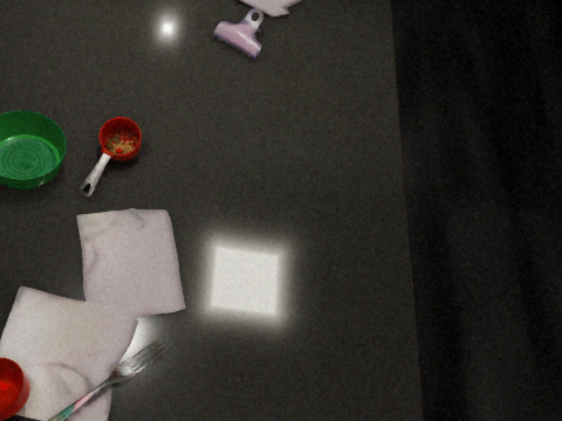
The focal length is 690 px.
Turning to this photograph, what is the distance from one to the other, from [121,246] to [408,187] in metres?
1.555

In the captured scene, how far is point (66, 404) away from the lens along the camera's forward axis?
0.862 metres

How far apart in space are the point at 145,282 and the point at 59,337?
137 mm

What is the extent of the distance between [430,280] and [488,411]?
43.2cm

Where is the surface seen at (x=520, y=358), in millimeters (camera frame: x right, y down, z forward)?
(749, 463, 2161)

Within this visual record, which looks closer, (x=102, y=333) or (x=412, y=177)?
(x=102, y=333)

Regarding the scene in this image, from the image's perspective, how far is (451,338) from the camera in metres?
2.130

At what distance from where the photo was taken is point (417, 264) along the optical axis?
2.235m

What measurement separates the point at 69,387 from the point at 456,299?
5.151 ft

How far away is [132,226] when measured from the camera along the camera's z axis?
1009 mm

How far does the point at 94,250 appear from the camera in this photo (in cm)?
97.4

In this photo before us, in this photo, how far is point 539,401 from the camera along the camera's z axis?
210.1 cm

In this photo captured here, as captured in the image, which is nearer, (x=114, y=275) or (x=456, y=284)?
(x=114, y=275)

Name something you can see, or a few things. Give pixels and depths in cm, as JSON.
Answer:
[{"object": "fork", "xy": [122, 370], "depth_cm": 90.1}, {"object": "clip", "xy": [251, 48], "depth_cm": 123.4}, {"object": "green container", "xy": [42, 143], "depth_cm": 103.6}, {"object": "white paper napkin", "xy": [117, 255], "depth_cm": 98.0}]

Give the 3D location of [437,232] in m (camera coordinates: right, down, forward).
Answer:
(0.526, 0.073, 2.323)

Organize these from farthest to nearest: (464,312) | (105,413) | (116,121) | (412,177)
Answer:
(412,177)
(464,312)
(116,121)
(105,413)

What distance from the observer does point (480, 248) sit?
2338mm

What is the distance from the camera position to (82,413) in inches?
33.91
